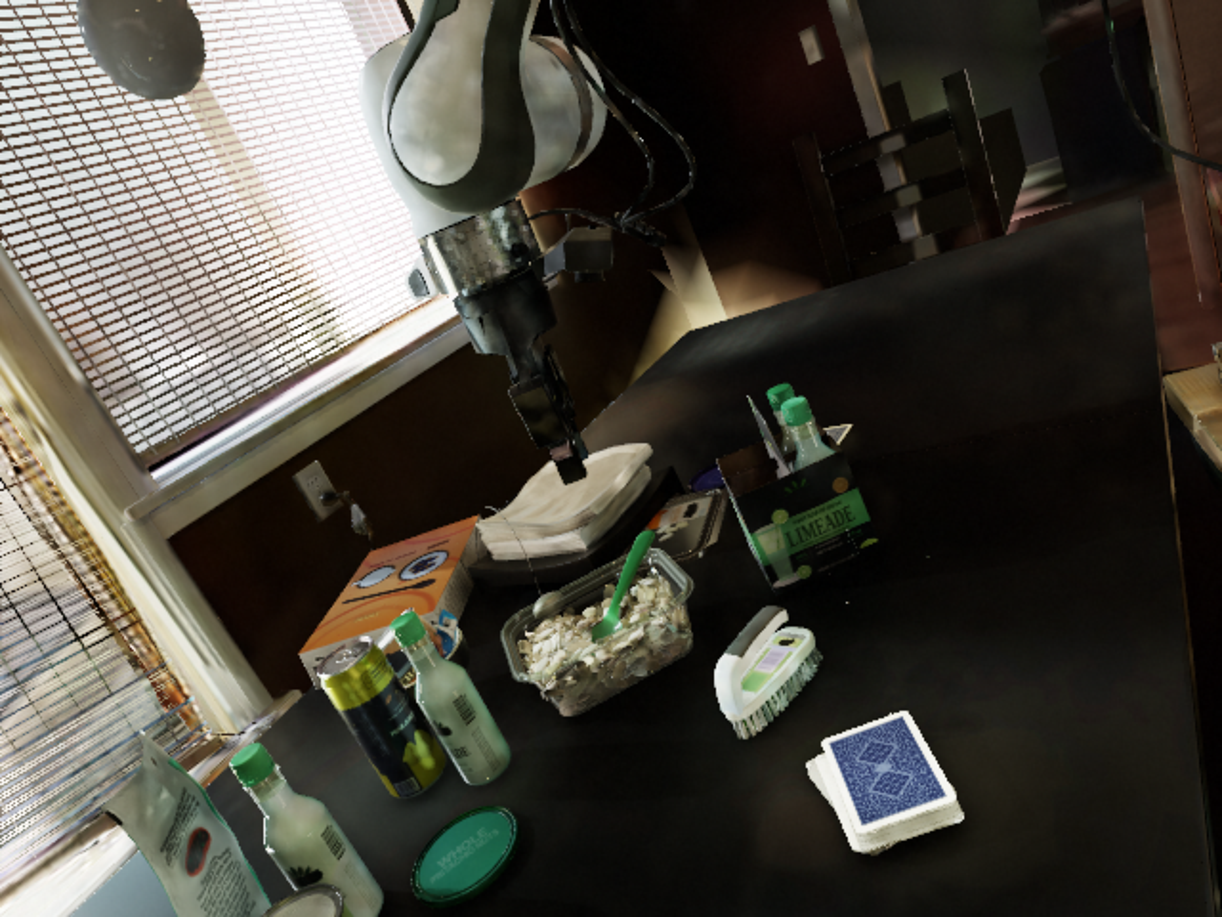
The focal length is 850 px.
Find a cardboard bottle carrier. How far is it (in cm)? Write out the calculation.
Position in the image: (766, 499)
Opposite edges: (735, 507), (847, 461)
Span in pixels = √((847 - 735)² + (507 - 461)²) = 121 px
Physical span ≈ 11.2 cm
Depth = focal length · physical span / span in pixels = 850 · 11.2 / 121 = 78.7 cm
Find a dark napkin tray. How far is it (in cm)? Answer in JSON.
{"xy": [657, 486], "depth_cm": 111.1}
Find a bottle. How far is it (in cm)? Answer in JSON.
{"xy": [287, 839], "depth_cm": 60.8}
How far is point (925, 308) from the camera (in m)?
1.451
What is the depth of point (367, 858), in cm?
72.0
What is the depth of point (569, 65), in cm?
57.2
